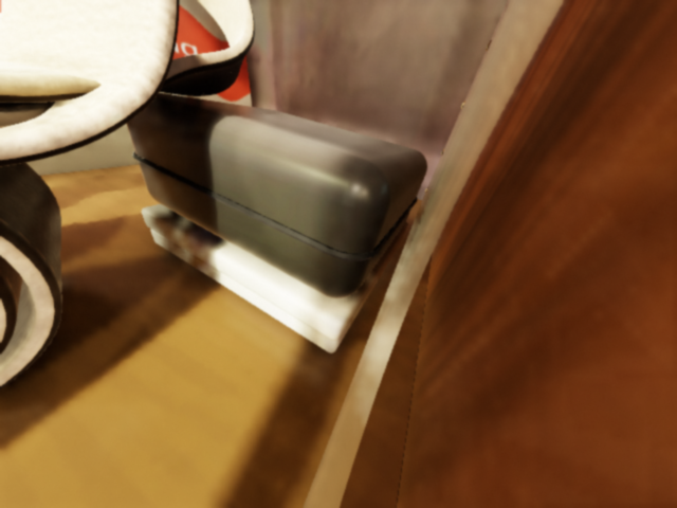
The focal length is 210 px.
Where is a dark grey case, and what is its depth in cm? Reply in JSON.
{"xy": [241, 171], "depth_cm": 5.6}
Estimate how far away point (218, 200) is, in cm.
6.5
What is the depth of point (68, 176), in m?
0.141
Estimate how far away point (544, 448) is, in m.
0.022
